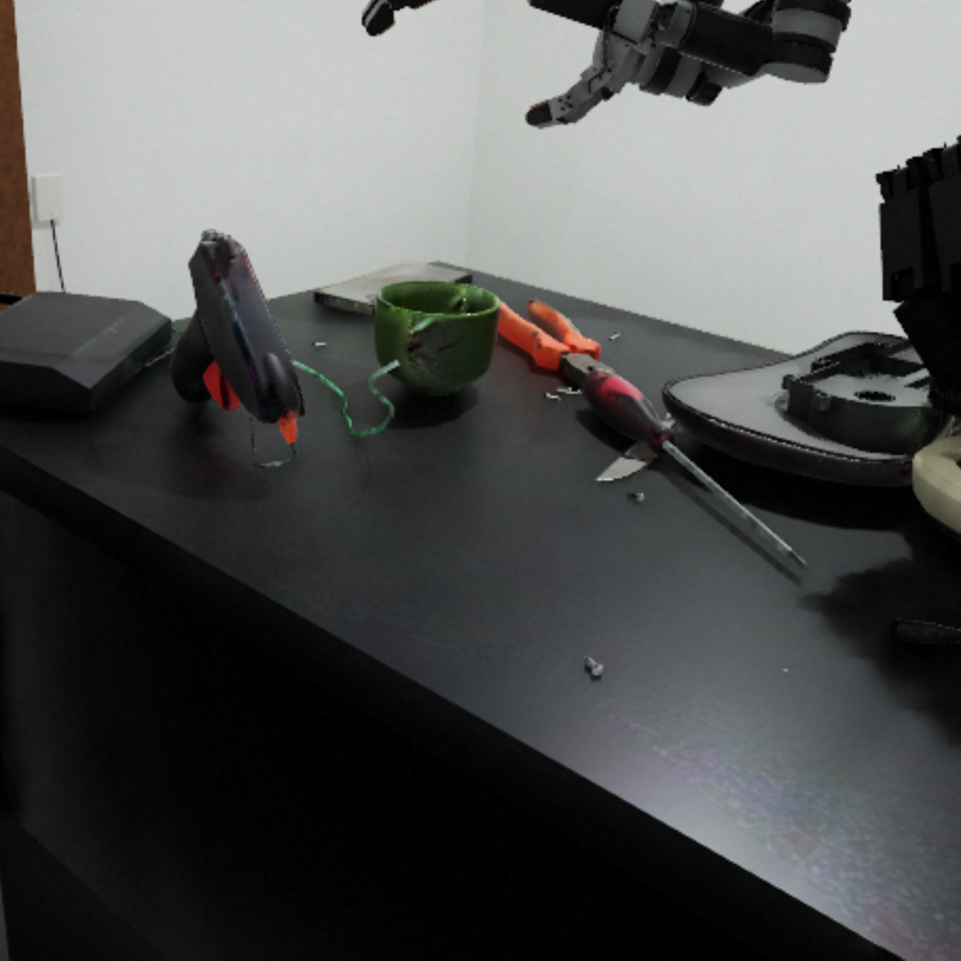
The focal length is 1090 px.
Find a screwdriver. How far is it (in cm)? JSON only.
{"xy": [614, 411], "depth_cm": 76.2}
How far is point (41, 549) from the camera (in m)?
0.76
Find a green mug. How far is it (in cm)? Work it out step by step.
Location: (415, 324)
Endpoints: (375, 337), (497, 337)
Apparent span = 497 − 375 = 122 px
Actual span ≈ 9.0 cm
Distance = focal length × actual span / apparent span = 1090 × 9.0 / 122 = 80.4 cm
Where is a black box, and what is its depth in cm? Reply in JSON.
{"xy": [83, 369], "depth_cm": 75.2}
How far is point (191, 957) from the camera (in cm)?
76.5
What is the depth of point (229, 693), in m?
0.65
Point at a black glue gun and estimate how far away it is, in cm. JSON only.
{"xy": [238, 312], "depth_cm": 67.4}
